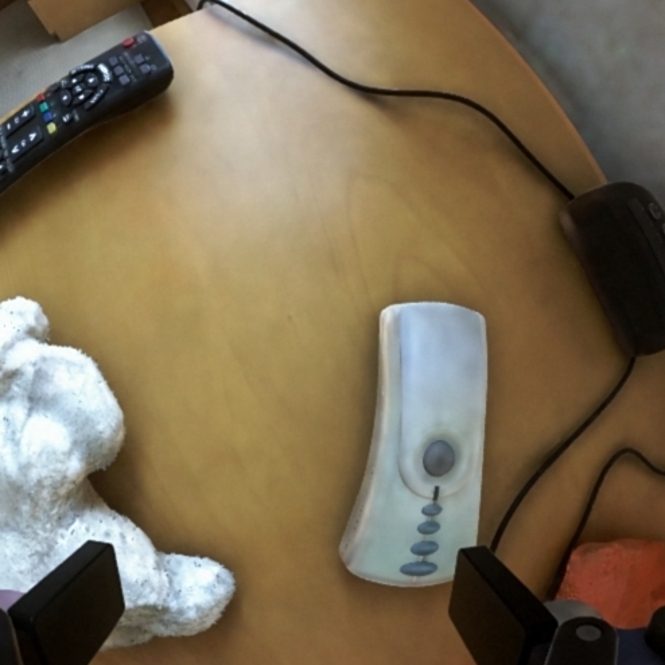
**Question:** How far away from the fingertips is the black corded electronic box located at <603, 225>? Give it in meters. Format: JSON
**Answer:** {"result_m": 0.227}

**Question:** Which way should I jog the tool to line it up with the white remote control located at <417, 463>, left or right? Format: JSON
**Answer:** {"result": "right"}

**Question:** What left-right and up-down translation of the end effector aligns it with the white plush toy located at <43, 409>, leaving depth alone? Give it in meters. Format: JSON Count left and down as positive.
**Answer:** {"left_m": 0.101, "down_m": -0.034}

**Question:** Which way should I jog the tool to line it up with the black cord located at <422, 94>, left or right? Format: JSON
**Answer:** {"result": "right"}

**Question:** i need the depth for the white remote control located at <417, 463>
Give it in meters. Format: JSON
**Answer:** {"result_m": 0.156}

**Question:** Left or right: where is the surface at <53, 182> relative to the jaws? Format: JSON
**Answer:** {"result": "left"}

